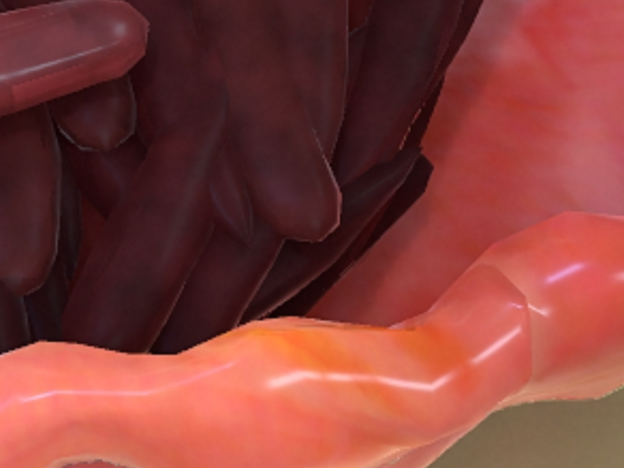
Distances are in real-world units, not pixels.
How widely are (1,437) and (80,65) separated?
5.4 cm

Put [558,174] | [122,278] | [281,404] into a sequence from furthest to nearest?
[558,174] → [122,278] → [281,404]

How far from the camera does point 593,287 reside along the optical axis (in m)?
0.139

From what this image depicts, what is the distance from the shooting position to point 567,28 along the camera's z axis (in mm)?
220

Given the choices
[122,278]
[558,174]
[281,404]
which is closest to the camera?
[281,404]

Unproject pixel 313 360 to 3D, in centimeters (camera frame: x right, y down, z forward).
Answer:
(0.0, 1.0, 13.6)

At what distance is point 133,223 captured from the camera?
0.173 m

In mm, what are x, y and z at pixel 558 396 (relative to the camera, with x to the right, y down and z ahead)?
(24, 16, 159)

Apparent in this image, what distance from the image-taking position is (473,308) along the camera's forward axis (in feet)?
0.456

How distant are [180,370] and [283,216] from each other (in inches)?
1.82

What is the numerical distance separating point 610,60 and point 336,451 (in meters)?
0.096

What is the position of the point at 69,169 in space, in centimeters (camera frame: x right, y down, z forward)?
(-2.7, -0.7, 18.3)

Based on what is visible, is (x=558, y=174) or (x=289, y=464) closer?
(x=289, y=464)

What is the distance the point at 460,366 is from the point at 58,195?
0.193 feet

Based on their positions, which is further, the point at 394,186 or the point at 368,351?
the point at 394,186

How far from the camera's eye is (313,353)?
0.136 metres

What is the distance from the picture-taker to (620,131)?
8.38 inches

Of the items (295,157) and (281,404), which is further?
(295,157)

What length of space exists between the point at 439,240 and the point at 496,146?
0.017m

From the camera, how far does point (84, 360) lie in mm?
136

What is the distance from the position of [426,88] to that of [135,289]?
4.6 cm

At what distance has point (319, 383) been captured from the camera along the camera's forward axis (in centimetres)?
13.6

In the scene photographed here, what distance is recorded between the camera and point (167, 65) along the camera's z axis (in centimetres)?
18.4
